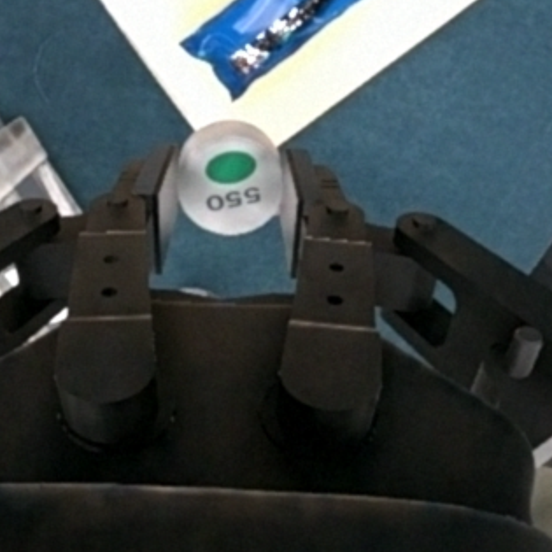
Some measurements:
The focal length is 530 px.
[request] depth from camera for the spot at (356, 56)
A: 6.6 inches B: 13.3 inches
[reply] B: 13.3 inches
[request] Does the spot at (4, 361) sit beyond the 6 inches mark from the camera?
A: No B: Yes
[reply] A: No
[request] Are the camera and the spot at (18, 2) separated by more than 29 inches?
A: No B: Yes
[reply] A: No
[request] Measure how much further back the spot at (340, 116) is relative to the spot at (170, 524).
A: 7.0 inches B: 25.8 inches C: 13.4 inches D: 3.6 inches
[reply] C: 13.4 inches
